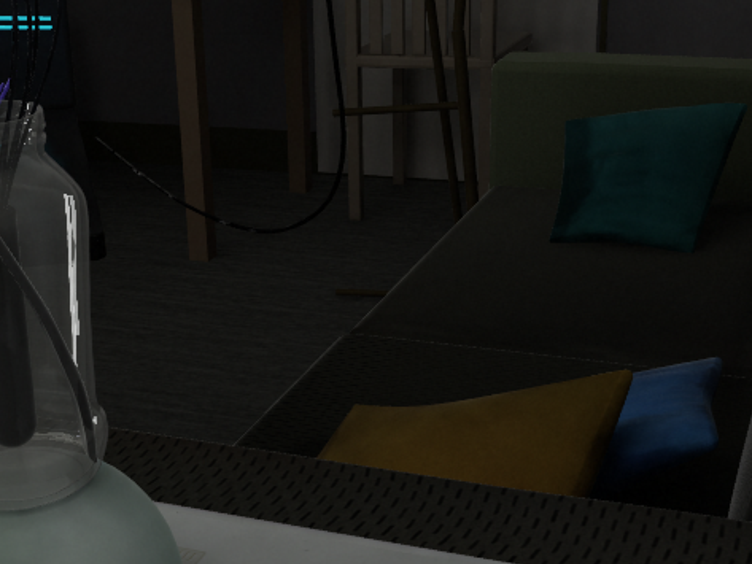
Edge to edge, how wide is the teal cushion @ [617, 193] (cm)? Number only.
22.4
So which is further, the green bowl or the teal cushion @ [617, 193]?
teal cushion
Can you tell how far the clear jar is from the camera (cm)? Number only.
54.9
